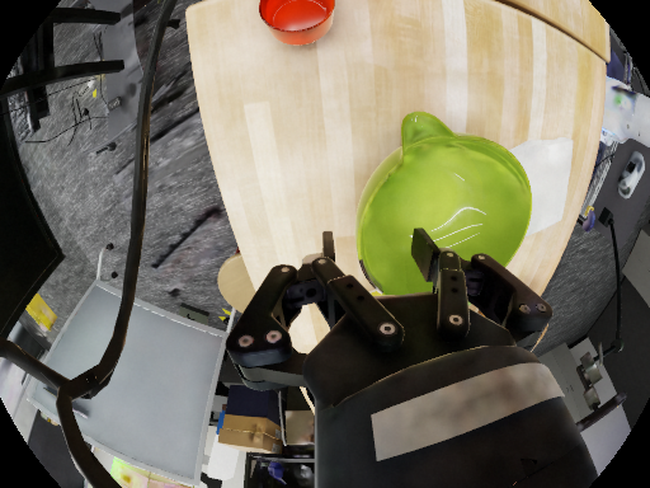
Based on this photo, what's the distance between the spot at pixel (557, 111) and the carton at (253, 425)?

They're about 181.0 cm apart.

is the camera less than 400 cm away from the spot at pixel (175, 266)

yes

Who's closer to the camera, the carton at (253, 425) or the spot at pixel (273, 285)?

The spot at pixel (273, 285) is in front.

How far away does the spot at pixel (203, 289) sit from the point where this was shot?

I'd say 172.5 cm.

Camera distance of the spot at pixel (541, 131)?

Approximately 21.4 cm.

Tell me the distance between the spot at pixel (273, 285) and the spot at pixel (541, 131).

It's about 36.7 cm.

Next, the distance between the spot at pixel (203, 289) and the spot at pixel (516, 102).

About 198.5 cm, straight-line.

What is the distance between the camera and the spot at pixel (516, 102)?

19.8 cm.

